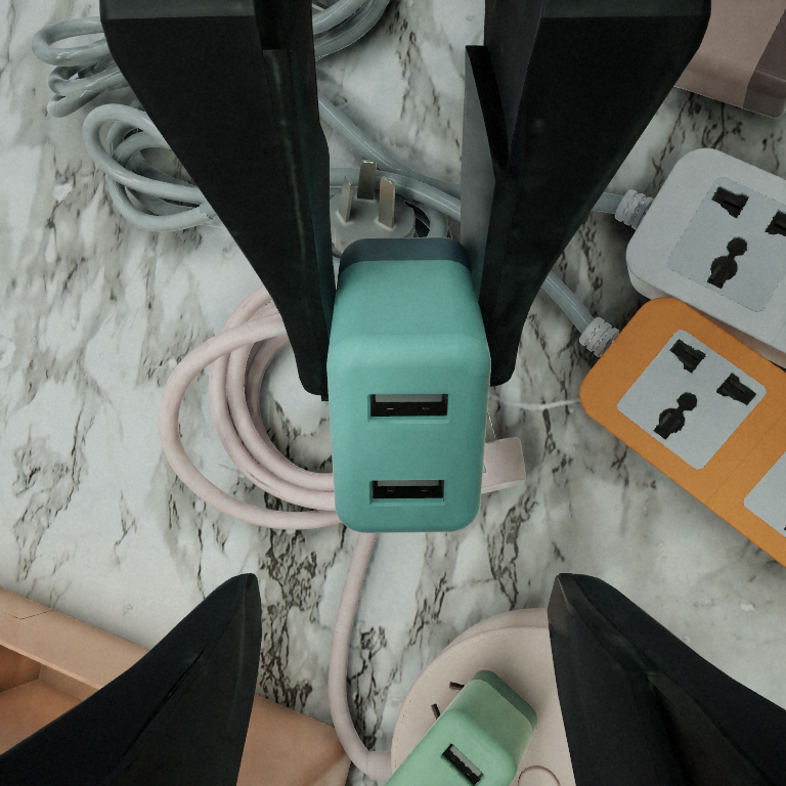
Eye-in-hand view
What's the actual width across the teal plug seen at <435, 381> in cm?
From the image, the width of the teal plug seen at <435, 381> is estimated at 2.6 centimetres.
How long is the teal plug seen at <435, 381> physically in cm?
Physically, the teal plug seen at <435, 381> is about 5.7 centimetres in length.
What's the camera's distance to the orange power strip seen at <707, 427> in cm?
Seen from the camera, the orange power strip seen at <707, 427> lies at a depth of 25.3 centimetres.
